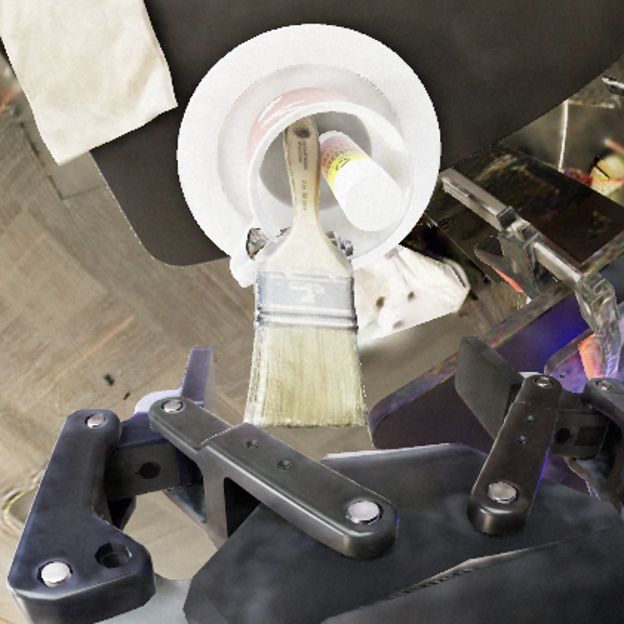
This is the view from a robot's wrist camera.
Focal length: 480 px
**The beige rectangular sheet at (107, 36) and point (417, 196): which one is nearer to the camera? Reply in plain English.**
Of point (417, 196) and the beige rectangular sheet at (107, 36), the one nearer the lens is the beige rectangular sheet at (107, 36).

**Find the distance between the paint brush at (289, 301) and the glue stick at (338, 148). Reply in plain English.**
Taking depth into account, the paint brush at (289, 301) and the glue stick at (338, 148) are 0.099 m apart.

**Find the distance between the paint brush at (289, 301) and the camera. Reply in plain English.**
Looking through the camera, the paint brush at (289, 301) is about 0.251 m away.

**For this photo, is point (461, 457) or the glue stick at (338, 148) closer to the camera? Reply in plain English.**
Checking point (461, 457) against the glue stick at (338, 148), the one with less depth is point (461, 457).

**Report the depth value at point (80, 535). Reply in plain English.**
The camera is separated from point (80, 535) by 0.068 m.

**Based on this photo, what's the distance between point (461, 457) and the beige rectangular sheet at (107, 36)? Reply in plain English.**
The real-world distance between point (461, 457) and the beige rectangular sheet at (107, 36) is approximately 0.322 m.

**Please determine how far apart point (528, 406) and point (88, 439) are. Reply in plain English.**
Point (88, 439) lies at a distance from point (528, 406) of about 0.100 m.

